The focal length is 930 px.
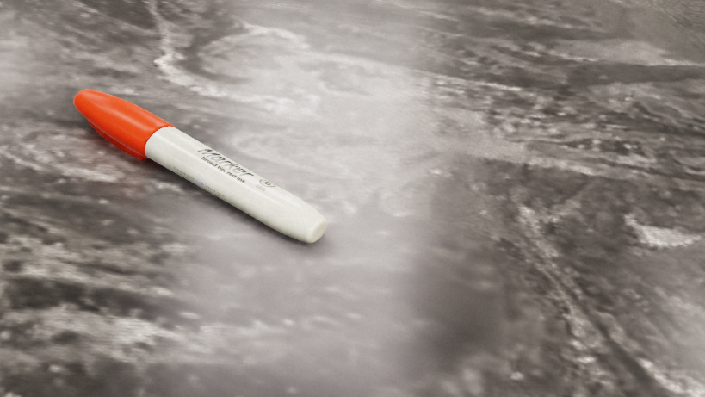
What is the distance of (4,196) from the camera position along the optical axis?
0.375 metres

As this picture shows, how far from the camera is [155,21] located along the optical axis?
0.544m

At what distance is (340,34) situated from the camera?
57.3 centimetres

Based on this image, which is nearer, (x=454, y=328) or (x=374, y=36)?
(x=454, y=328)

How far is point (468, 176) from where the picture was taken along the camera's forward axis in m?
0.448

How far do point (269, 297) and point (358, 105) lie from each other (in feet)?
0.569

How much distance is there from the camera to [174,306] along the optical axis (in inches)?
13.19

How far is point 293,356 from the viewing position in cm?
32.2

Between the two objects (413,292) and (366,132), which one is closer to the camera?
(413,292)

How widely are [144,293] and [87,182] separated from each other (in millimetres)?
78

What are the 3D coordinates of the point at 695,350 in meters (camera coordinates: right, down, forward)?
(0.133, 0.059, 0.362)

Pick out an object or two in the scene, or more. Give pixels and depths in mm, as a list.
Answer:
- red capped marker pen (230, 174): 388 mm

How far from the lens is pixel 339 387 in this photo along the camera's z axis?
31.3 cm

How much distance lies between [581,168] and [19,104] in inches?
10.92

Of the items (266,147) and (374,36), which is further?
(374,36)

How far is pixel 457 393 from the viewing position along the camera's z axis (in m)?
0.320

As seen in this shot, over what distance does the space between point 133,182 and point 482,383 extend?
6.77 inches

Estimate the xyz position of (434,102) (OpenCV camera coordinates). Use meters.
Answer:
(0.045, -0.052, 0.511)
